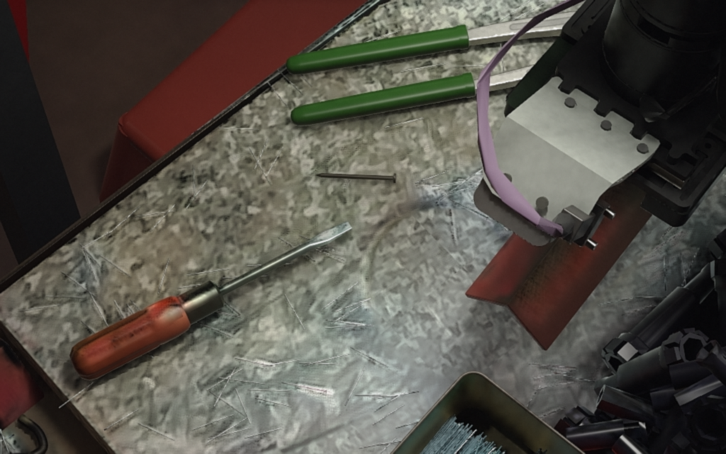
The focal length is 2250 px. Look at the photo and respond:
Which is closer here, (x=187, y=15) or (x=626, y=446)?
(x=626, y=446)

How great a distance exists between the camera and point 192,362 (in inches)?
45.23

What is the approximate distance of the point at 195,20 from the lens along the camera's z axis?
210.3 cm

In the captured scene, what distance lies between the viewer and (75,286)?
1169mm

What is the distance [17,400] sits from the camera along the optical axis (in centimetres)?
116.4

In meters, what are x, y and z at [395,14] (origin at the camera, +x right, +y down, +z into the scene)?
(0.018, -0.117, 1.232)

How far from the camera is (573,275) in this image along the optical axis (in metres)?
1.123

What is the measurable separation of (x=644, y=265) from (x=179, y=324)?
9.55 inches

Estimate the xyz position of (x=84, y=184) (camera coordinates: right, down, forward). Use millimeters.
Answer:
(-253, -38, 2033)

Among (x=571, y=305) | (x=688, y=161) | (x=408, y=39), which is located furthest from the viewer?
(x=408, y=39)

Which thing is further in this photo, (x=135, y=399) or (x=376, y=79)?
(x=376, y=79)

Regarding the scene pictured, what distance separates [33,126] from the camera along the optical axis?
4.707ft

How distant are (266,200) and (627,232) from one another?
19.1 cm

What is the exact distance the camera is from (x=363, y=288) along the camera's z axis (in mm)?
1164

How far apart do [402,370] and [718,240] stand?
0.573 feet

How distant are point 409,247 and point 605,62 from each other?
177 millimetres

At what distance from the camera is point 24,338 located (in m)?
1.157
